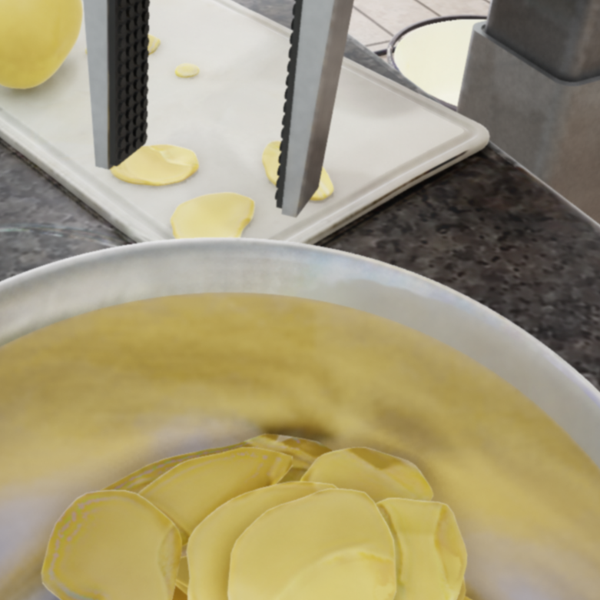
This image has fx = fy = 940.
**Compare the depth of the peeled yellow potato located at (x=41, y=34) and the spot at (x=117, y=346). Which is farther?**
The peeled yellow potato located at (x=41, y=34)

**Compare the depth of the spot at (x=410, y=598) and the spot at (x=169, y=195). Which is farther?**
The spot at (x=169, y=195)

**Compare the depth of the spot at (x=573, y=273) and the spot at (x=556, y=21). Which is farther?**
The spot at (x=556, y=21)

